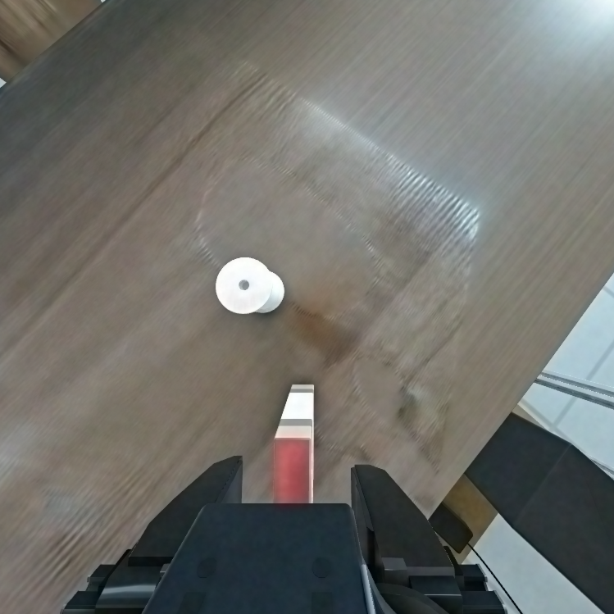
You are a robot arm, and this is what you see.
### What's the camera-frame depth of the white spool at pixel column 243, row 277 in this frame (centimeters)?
About 13.5 centimeters.

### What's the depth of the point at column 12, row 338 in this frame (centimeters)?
About 19.3 centimeters.

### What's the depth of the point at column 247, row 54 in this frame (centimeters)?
About 18.3 centimeters.

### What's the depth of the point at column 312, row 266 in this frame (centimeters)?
About 18.3 centimeters.

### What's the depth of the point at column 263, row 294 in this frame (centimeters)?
About 13.5 centimeters.

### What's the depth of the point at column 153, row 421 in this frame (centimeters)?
About 19.0 centimeters.

